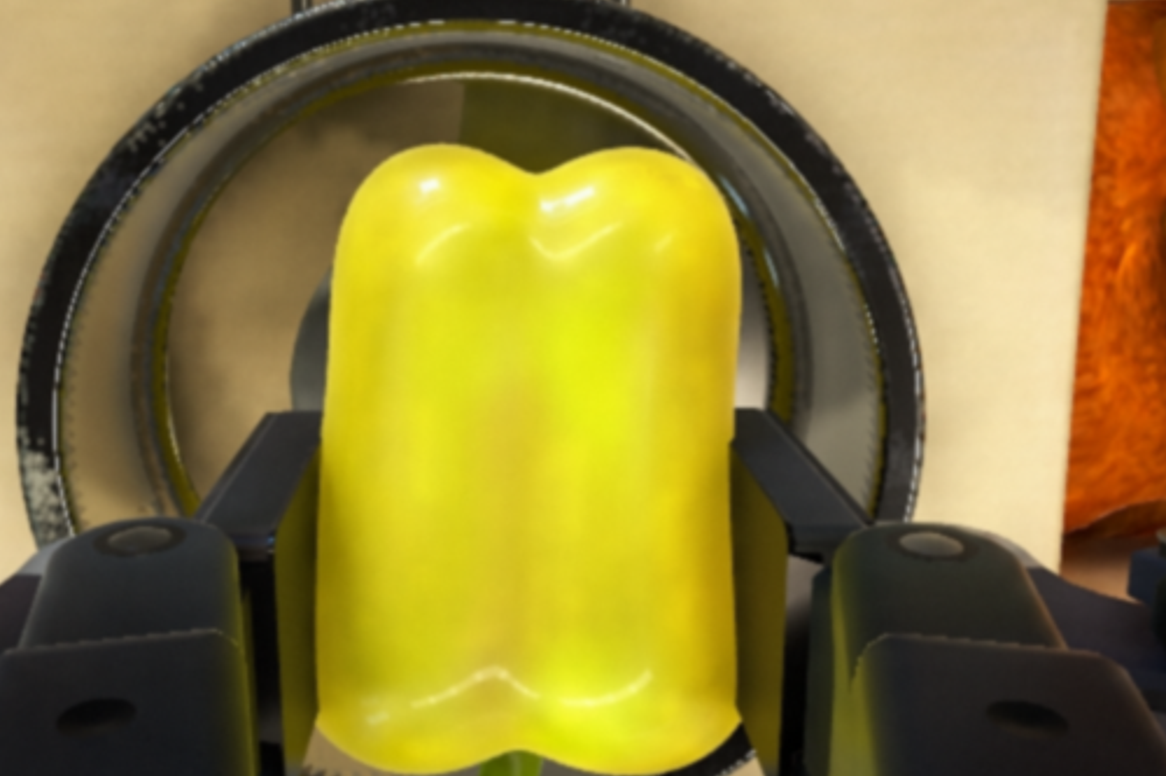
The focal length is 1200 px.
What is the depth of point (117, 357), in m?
0.148
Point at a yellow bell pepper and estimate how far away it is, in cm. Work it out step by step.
Position in the image: (542, 311)
Opposite edges: (320, 466), (729, 466)
Span in the image = 729 − 320 = 409 px
Physical span ≈ 3.6 cm
Distance = focal length × physical span / span in the image = 1200 × 3.6 / 409 = 10.6 cm
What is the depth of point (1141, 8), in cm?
20.0
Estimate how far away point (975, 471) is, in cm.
16.7
